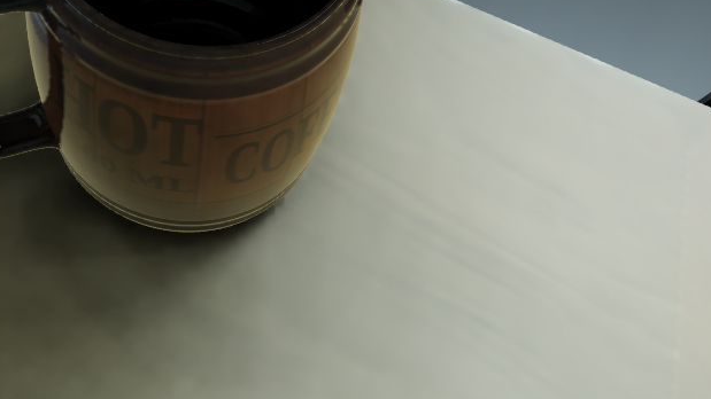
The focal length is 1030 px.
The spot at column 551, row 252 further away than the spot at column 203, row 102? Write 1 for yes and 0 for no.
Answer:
1
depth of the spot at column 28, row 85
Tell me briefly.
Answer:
About 13.7 inches.
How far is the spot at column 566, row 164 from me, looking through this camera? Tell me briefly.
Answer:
It's roughly 14.8 inches from the lens.
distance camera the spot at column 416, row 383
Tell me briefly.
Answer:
Maybe 13.0 inches.
